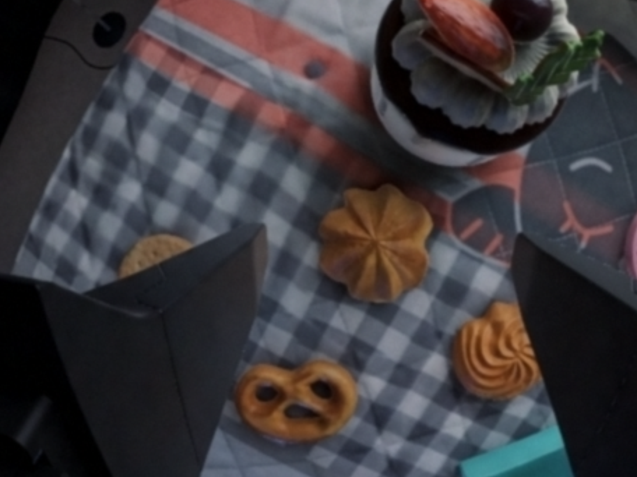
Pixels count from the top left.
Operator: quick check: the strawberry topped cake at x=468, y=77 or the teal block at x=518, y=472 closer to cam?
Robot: strawberry topped cake
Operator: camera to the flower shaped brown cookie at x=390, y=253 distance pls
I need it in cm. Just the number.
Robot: 16.7
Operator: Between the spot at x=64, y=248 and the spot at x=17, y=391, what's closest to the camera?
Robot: spot at x=17, y=391
